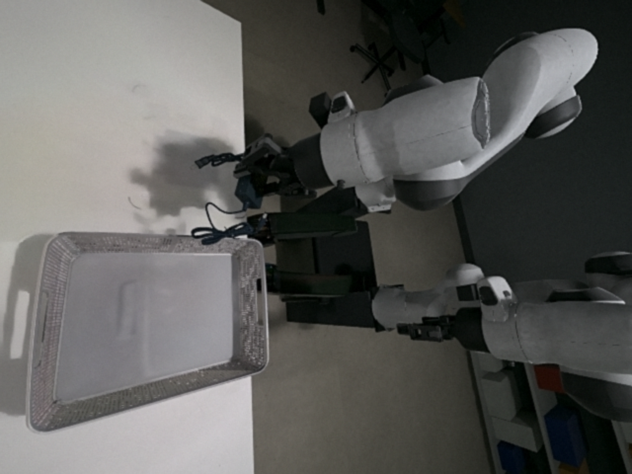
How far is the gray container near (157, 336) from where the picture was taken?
21.0 in
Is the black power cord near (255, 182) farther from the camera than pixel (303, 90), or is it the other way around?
pixel (303, 90)
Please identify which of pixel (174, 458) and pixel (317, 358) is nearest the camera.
pixel (174, 458)
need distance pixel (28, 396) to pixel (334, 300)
37.7 in
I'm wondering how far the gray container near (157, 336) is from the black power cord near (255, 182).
15.8 in
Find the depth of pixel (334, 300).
45.9 in
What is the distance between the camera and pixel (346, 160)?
11.8 in
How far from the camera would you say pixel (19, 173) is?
18.7 in
